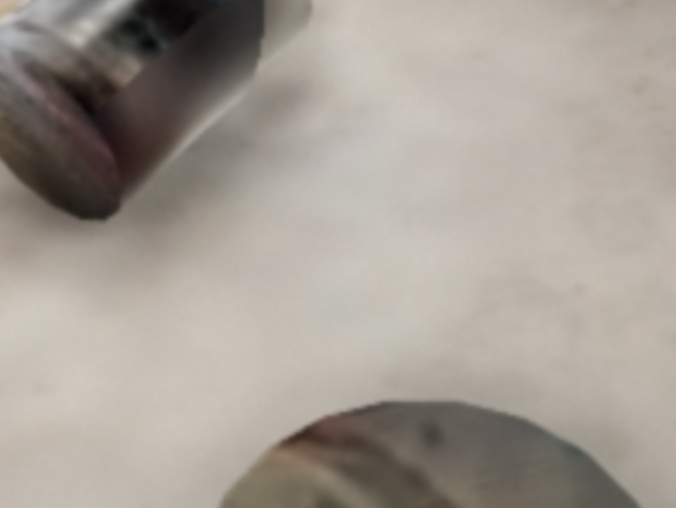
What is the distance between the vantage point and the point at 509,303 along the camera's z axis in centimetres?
20.7

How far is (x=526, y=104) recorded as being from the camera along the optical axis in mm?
237

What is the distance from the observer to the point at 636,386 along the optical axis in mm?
195

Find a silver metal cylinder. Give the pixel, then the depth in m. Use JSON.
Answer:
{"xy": [125, 94], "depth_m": 0.205}

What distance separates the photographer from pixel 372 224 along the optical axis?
22.0 centimetres

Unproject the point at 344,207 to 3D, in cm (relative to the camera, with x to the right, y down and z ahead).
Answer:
(0.1, -0.6, 22.3)

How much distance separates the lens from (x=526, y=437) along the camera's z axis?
0.165 m

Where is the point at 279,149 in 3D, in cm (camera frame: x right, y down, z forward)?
(-0.8, -1.5, 23.4)

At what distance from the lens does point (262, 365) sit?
0.661 ft

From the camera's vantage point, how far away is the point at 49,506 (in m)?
0.185

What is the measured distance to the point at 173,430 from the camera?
194 millimetres
